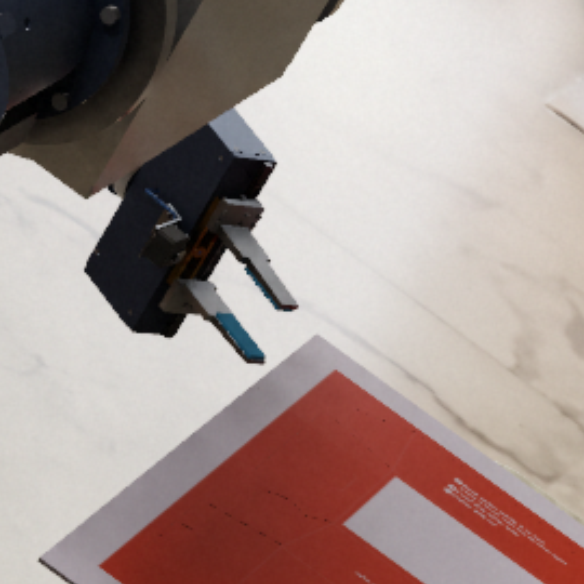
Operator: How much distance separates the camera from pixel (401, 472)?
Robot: around 12.6ft
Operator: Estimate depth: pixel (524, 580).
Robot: around 12.5ft
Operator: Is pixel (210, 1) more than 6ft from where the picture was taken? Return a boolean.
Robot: true
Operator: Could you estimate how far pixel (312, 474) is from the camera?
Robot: around 12.4ft
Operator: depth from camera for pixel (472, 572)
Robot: around 12.4ft
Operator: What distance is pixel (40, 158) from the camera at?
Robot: around 10.4ft
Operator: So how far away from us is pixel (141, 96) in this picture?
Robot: around 10.1ft
